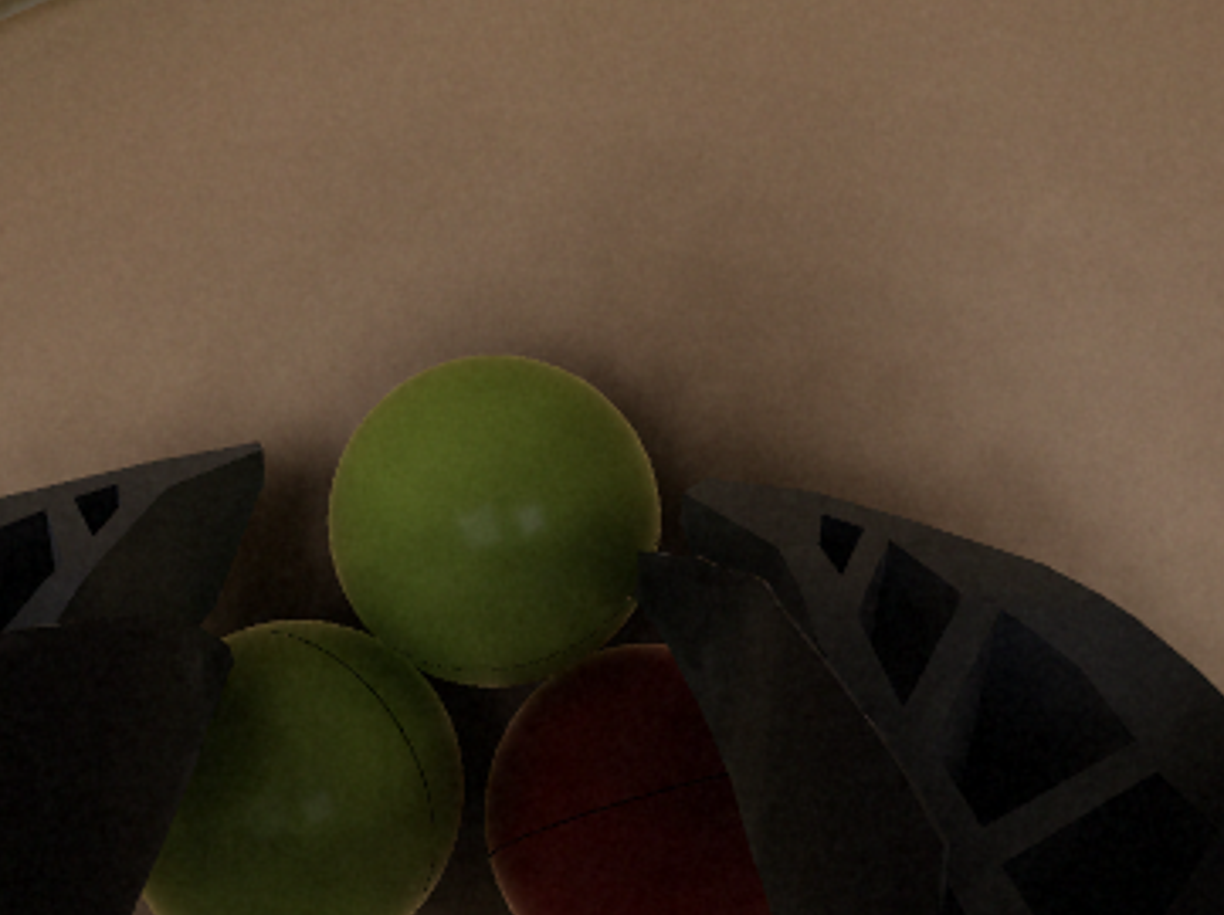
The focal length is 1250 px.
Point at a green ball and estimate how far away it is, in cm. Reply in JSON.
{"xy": [500, 486], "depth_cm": 11.3}
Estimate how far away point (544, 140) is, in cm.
15.2
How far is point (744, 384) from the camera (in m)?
0.150
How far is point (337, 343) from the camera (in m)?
0.149
